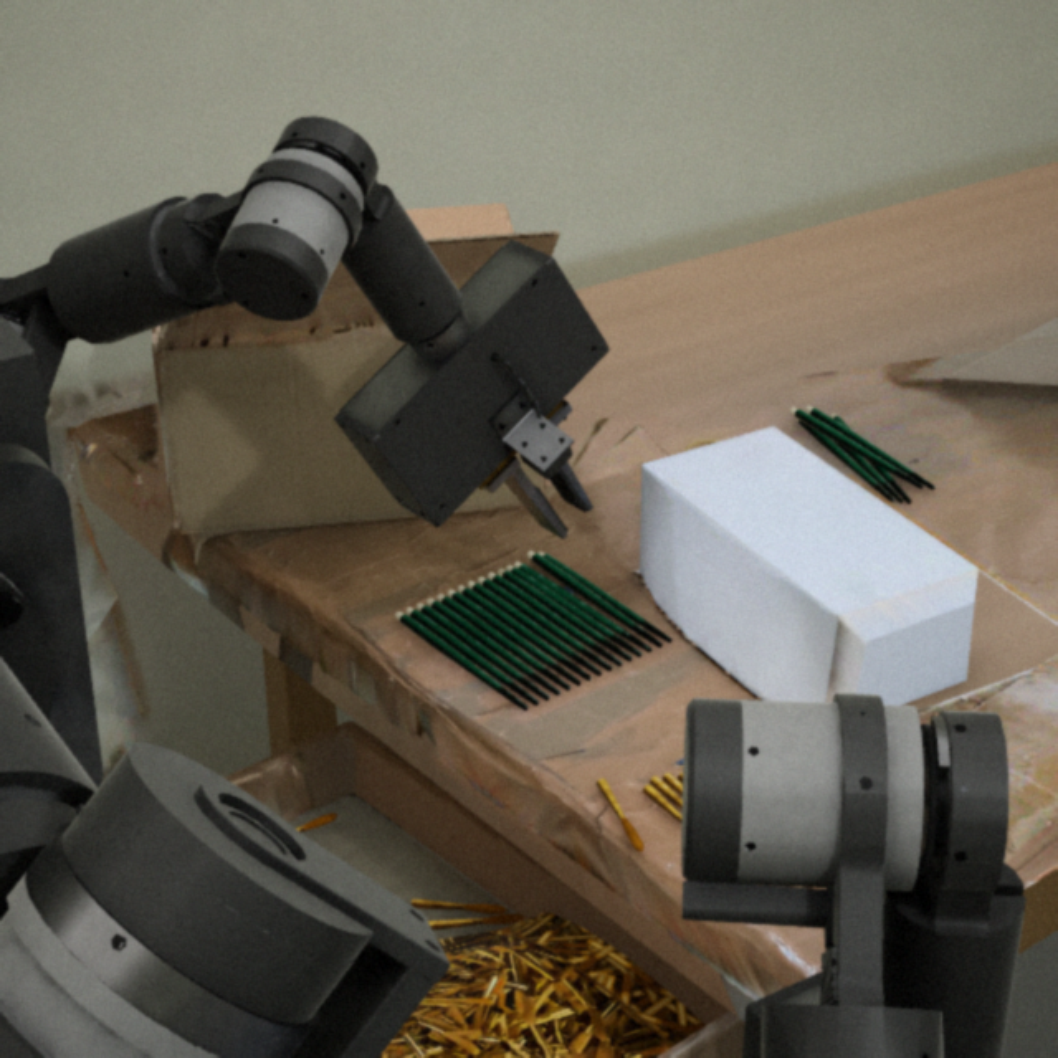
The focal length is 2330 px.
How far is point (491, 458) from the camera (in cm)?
140.9
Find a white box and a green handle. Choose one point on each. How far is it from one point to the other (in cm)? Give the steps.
White box: pixel (868, 602), depth ≈ 140.1 cm
Green handle: pixel (524, 609), depth ≈ 154.1 cm
Gap in the image plane ≈ 20.7 cm
Depth gap = 154.1 - 140.1 = 14.0 cm
Distance = sqrt(gap in the image plane^2 + depth gap^2) = sqrt(20.7^2 + 14.0^2) = 25.0 cm
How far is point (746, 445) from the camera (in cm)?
157.0
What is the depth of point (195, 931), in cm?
59.3
